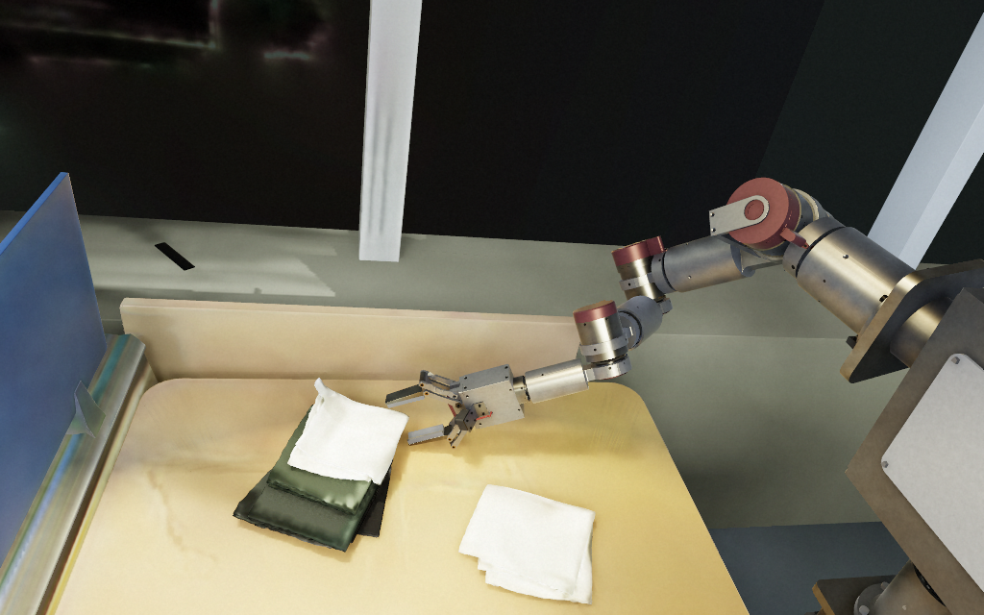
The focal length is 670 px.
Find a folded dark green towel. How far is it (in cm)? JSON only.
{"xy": [276, 510], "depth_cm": 92.9}
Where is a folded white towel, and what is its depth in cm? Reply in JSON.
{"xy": [370, 439], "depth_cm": 100.0}
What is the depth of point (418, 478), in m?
1.07
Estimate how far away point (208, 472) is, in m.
1.01
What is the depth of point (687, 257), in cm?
111.0
